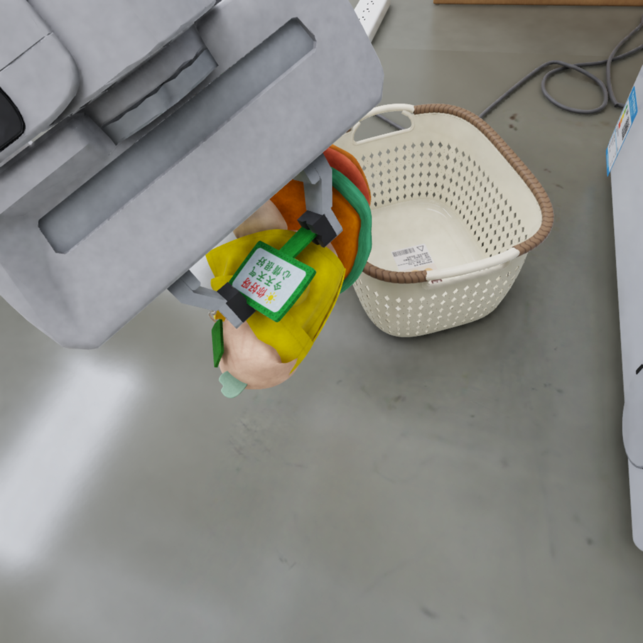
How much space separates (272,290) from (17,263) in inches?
4.35

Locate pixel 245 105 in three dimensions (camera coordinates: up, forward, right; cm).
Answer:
(9.5, 19.5, -3.3)

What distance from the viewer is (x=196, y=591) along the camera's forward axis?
1.434ft

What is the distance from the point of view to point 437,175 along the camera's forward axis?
2.459 ft

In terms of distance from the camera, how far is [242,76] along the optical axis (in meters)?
0.19

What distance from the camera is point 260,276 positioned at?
9.60 inches

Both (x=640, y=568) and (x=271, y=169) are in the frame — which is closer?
(x=271, y=169)

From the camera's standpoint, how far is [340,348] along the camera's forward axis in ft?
1.90

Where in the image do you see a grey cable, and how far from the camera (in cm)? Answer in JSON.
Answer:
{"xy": [574, 66], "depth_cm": 86.3}

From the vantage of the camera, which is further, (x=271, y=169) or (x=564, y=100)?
(x=564, y=100)

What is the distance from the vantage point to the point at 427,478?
0.47 m

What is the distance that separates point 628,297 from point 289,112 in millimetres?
467

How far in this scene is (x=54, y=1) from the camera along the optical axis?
0.433 feet

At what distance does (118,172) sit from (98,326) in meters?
0.07

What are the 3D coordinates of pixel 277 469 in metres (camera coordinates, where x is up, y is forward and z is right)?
(-0.165, 0.497, -0.049)

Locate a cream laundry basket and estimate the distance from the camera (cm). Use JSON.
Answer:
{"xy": [412, 241], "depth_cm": 66.5}

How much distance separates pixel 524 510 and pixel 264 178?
42.1cm

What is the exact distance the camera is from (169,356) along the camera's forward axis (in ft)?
1.96

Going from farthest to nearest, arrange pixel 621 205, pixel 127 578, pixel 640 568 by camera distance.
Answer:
pixel 621 205
pixel 127 578
pixel 640 568
